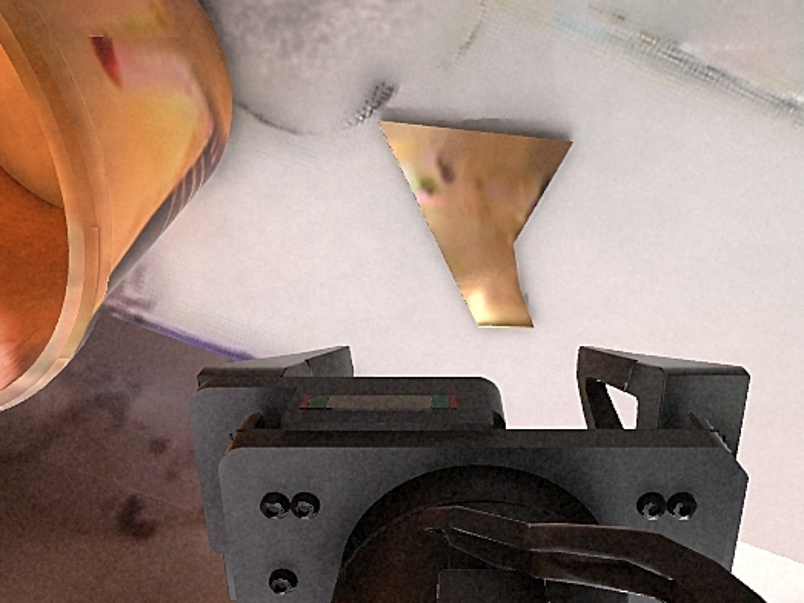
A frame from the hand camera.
### How far off is point (225,117) from whoever took this picture?
33.4 cm

### I need to center on point (174,136). Shift left or right?
Left

### What would it take, sideways and vertically, for the arm to point at point (225,117)?
13.1 cm left, 7.9 cm up

### Need the left-right offset of point (3,316) wrt the fingertips.
21.6 cm left

### How far above or below the gripper's pointing line does point (174,136) sit in the in-hand camera?
7.6 cm up

### Can you tell how far point (174,136) is from the camera?
25.4 cm

### how far is point (3,316) in front of gripper along the direction its pointing
6.3 cm

